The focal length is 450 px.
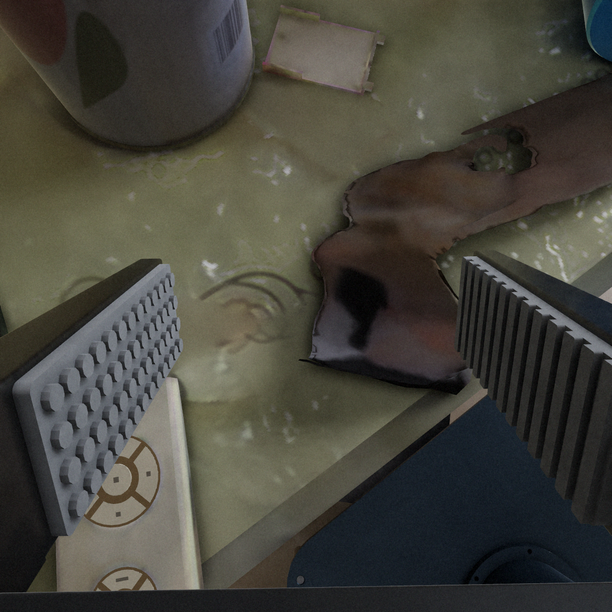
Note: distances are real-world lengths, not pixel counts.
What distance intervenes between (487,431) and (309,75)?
627 mm

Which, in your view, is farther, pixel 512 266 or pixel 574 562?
pixel 574 562

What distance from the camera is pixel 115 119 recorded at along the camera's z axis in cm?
19.7

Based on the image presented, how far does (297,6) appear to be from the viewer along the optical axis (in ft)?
0.783

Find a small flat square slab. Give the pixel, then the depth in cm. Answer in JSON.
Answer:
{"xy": [346, 70], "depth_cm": 23.0}

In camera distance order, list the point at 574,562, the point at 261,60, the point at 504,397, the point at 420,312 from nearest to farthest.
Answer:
the point at 504,397 → the point at 420,312 → the point at 261,60 → the point at 574,562

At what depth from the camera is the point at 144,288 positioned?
8.4cm

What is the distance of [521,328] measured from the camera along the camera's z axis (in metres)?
0.071

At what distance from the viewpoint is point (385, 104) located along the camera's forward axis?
0.228 m

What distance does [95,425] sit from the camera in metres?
0.063

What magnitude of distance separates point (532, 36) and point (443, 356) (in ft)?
0.586

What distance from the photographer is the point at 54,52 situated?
160mm

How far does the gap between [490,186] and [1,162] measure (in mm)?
226

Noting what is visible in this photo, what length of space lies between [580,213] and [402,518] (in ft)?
1.890

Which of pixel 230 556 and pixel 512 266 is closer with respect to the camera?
pixel 512 266

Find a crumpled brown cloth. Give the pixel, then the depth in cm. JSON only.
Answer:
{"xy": [386, 335], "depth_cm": 19.7}

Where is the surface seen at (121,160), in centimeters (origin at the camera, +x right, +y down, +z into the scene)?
(-8.9, -7.0, 21.9)

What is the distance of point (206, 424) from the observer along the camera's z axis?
19.6cm

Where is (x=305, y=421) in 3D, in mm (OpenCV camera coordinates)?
(0, 50, 197)
